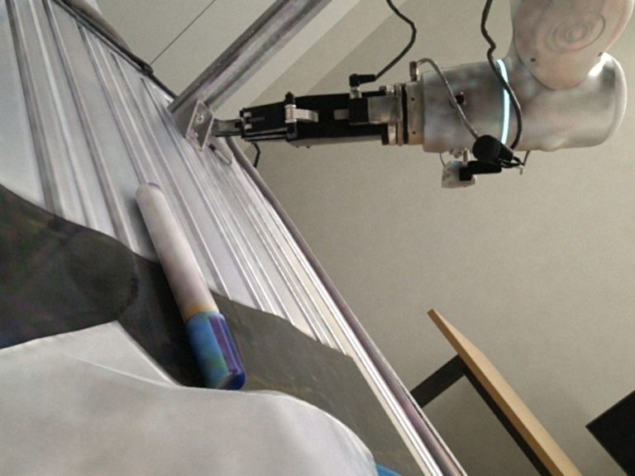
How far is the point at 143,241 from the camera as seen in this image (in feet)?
0.95

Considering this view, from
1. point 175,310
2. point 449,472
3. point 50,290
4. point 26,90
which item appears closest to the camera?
point 50,290

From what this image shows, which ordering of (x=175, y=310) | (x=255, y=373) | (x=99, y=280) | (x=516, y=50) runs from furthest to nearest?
(x=516, y=50)
(x=255, y=373)
(x=175, y=310)
(x=99, y=280)

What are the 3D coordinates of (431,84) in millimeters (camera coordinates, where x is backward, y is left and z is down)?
(-559, -120, -162)

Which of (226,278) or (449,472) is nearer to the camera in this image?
(226,278)

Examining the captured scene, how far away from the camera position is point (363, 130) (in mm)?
583

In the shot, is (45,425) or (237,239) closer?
(45,425)

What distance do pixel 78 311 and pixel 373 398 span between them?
0.942 ft

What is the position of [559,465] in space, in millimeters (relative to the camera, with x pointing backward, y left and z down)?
(-1561, -713, 672)

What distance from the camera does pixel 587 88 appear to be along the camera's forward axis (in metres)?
0.53

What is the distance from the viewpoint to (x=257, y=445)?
0.465 ft

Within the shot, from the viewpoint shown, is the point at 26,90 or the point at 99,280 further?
the point at 26,90

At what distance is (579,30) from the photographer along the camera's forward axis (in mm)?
477

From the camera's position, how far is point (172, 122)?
0.55m

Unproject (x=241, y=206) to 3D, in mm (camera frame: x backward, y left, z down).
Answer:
(-543, 78, -33)

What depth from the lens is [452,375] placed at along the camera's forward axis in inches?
81.54

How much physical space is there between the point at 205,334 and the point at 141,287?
40mm

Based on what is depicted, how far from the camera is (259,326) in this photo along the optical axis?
0.34 meters

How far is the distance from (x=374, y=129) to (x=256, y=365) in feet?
1.18

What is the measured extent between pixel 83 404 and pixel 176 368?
3.27 inches

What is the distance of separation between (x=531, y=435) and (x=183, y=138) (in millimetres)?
1457

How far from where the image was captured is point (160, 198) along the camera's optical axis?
0.31m

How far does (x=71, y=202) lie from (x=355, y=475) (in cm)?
18.5
